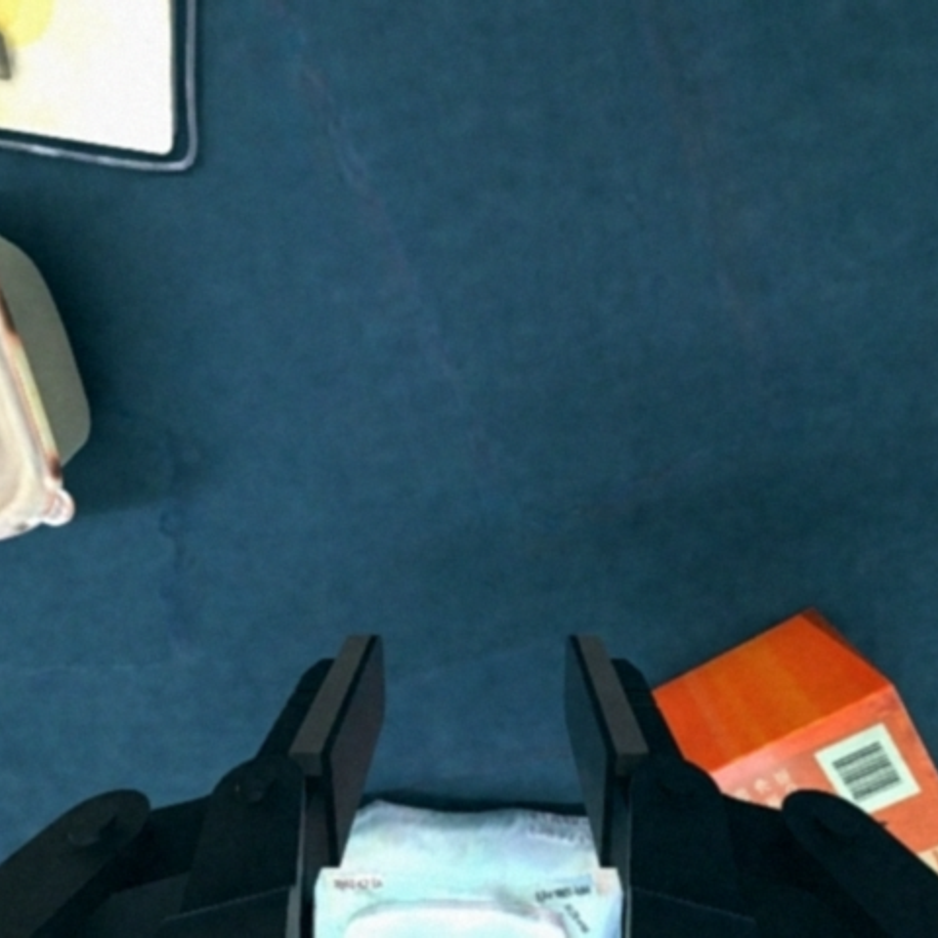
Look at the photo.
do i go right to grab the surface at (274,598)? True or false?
false

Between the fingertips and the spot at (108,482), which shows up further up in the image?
the spot at (108,482)

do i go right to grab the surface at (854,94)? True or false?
true

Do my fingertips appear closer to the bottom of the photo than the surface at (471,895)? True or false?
false

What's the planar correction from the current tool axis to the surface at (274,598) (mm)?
left: 98; down: 45

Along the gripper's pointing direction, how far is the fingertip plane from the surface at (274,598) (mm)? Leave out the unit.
128

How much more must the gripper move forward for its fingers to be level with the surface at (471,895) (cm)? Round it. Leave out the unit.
10

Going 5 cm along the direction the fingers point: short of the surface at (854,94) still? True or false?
true

